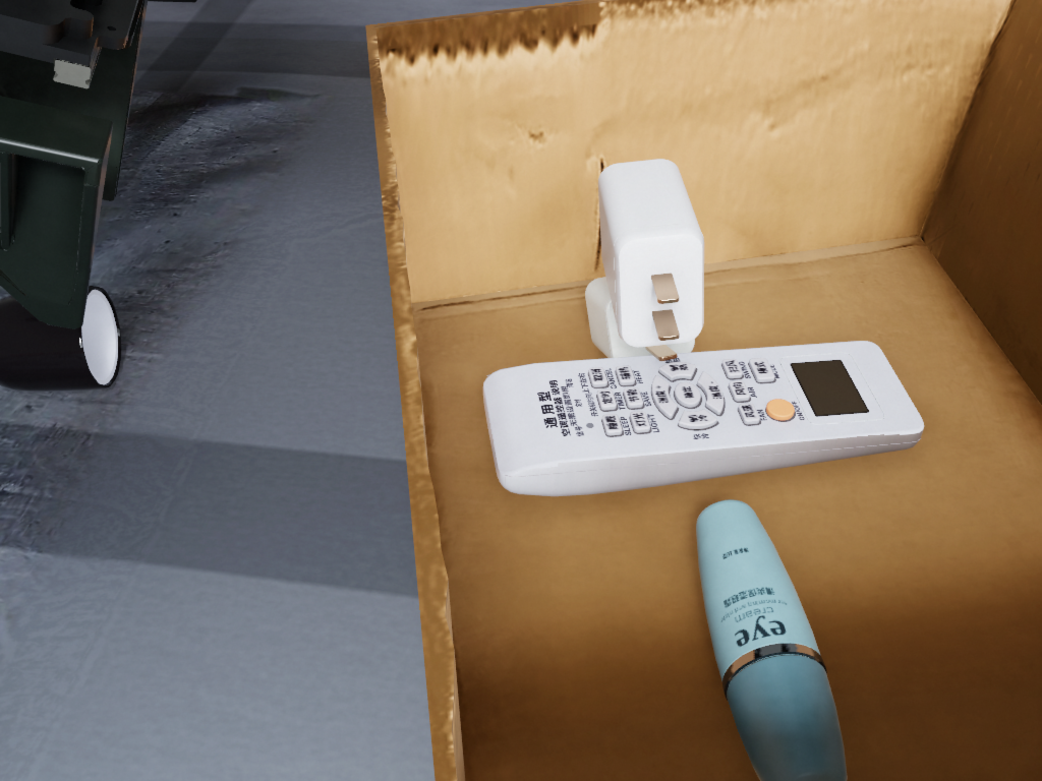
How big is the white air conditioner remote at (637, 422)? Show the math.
Physical size ≈ 13.3 cm
Endpoints: (489, 433), (913, 404)
Size in pixels = √((913 - 489)² + (433 - 404)²) = 425 px
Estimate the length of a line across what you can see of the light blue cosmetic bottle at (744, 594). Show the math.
Physical size ≈ 2.4 cm
Endpoints: (704, 605), (791, 582)
Size in pixels = √((791 - 704)² + (605 - 582)²) = 90 px
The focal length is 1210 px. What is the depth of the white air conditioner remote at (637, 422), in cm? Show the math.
Depth = focal length × physical size / size in pixels = 1210 × 13.3 / 425 = 37.9 cm
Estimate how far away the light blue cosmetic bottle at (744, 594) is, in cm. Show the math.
Depth = focal length × physical size / size in pixels = 1210 × 2.4 / 90 = 32.3 cm
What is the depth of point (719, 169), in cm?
43.5
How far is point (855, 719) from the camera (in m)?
0.31
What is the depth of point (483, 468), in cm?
38.6
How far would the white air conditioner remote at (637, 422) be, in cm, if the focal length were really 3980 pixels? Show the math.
Depth = focal length × physical size / size in pixels = 3980 × 13.3 / 425 = 124.6 cm
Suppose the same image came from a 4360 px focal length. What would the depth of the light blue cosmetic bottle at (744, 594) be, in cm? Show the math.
Depth = focal length × physical size / size in pixels = 4360 × 2.4 / 90 = 116.3 cm
